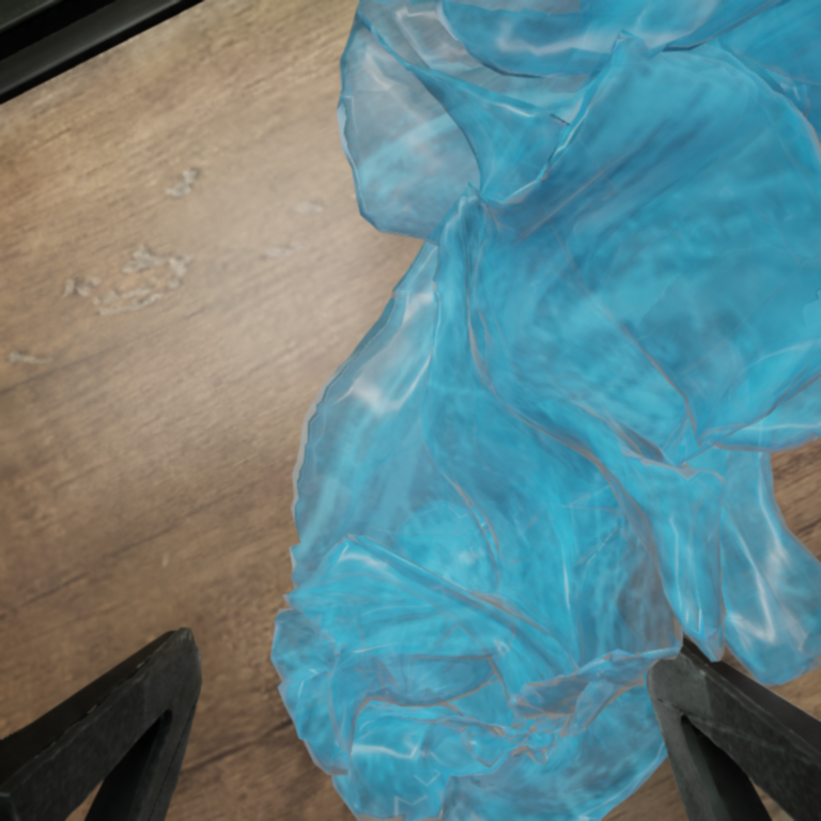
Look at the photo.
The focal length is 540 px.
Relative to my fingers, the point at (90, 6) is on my left.
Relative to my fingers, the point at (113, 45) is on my left.
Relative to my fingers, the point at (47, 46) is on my left.
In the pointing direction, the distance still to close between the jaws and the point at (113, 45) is 11 cm.
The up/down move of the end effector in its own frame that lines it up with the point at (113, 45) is 13 cm up.
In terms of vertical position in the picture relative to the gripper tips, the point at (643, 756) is further down.
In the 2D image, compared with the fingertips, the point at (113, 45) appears higher.
